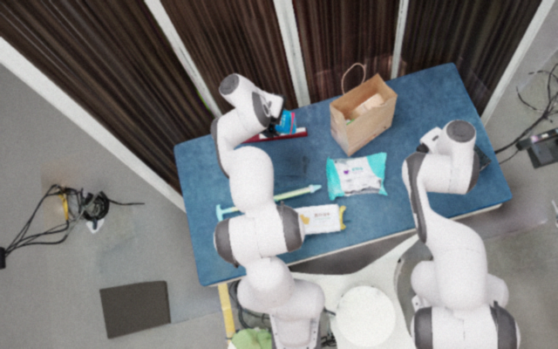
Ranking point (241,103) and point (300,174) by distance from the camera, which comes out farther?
Point (300,174).
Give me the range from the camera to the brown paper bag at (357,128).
179 centimetres.
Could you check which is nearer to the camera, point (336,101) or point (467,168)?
Point (467,168).
